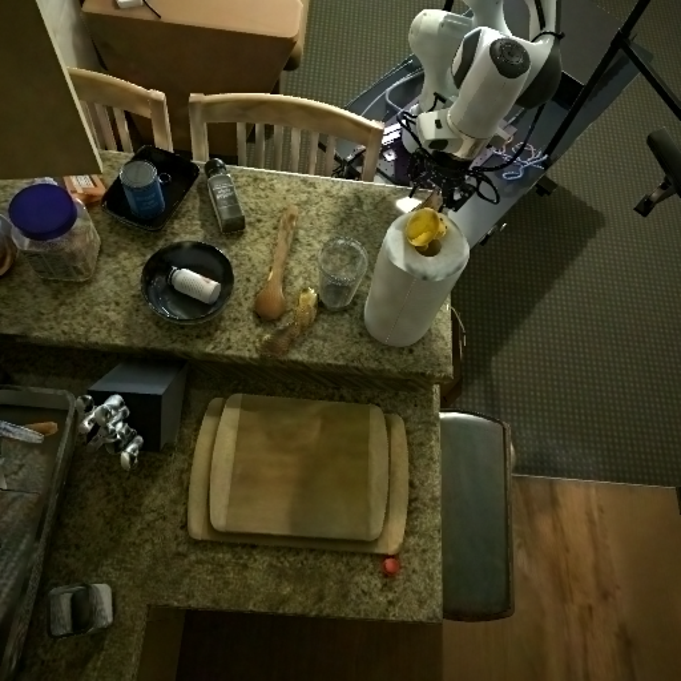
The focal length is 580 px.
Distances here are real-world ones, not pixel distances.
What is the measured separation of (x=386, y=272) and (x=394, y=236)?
6.4 centimetres

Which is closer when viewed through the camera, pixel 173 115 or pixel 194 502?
pixel 194 502

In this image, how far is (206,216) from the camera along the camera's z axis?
1323 mm

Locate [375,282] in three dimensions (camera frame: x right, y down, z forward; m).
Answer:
(0.067, -0.110, 1.101)

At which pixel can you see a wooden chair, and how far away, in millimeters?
[349,128], 1419 millimeters

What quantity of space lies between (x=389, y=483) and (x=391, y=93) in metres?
1.267

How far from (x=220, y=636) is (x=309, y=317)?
1182mm

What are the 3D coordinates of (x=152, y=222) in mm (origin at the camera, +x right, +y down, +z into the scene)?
(-419, -262, 1296)

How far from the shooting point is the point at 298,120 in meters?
1.431

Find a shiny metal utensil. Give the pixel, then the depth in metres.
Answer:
[132,451], 0.964 metres

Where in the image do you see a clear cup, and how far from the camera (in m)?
[334, 287], 1.148 m

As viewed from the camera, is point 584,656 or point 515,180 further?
point 584,656

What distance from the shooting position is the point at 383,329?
1184 mm

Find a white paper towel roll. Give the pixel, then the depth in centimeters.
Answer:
(408,291), 103.2 centimeters

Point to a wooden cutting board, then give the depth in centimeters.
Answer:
[268, 474], 118.2 centimeters

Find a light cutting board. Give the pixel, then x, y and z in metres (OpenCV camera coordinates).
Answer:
(202,507), at (-0.274, 0.332, 1.157)

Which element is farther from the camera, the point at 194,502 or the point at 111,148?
the point at 111,148

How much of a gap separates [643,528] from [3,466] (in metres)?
2.063

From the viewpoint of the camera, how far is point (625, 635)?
196.1cm

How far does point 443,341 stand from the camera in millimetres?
1260

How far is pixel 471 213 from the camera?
170.5cm

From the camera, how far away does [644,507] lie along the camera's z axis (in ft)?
7.058

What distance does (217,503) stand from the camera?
3.765 feet
